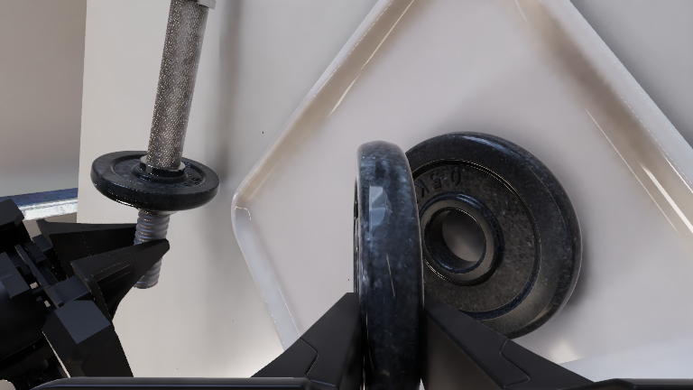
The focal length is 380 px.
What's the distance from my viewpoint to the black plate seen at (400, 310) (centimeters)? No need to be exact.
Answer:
Somewhere near 9 cm.
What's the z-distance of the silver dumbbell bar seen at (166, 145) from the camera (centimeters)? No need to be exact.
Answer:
Somewhere near 29 cm.
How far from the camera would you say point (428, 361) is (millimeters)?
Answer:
It's roughly 89 mm from the lens.
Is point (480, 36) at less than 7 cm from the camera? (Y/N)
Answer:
N.
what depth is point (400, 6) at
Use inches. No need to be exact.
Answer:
Approximately 7 in.
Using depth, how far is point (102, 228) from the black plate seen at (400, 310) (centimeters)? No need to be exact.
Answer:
Roughly 31 cm in a straight line.
